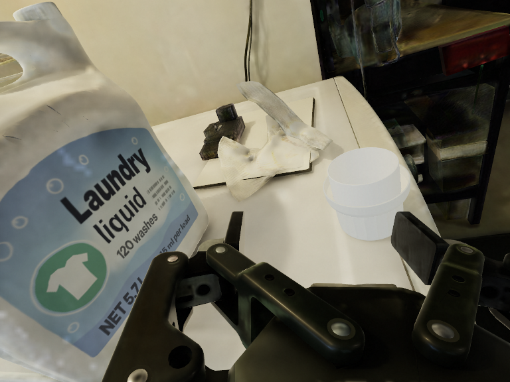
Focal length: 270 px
How far the fingers are from the crumpled cloth @ (232, 154), in meters? Use a full sentence. The gap from the gripper tips to the crumpled cloth @ (232, 154) is around 0.273 m.
Which direction along each gripper axis, and how far, to get the fingertips on the black block @ (237, 126), in meters? Use a full sentence. Relative to the jaws and in their own frame, the black block @ (237, 126) is 0.077 m left, 0.009 m up and 0.371 m forward.
does the white round container @ (366, 199) fall within 0.1 m of gripper tips
(Y/N) Y
How far does point (133, 235) sit to either side of the jaws, in meters? Use a full sentence. The TCP must translate sideways to align with point (133, 235), by 0.142 m left.
How far does point (372, 126) sit from the gripper fingertips, in meters? Tell me briefly. Straight-line range from the fingertips to point (372, 126): 0.314 m.
Up-down offset from the TCP line to point (133, 235), per the wrist camera, in meters? Use a full sentence. To bring the jaws onto point (133, 235) vertically in the wrist view, the gripper should travel 0.043 m down.
Report fingertip-to-point (287, 138) range. Report lengths in meters. Use a full sentence. Point (287, 138) lies roughly 0.295 m from the fingertips.
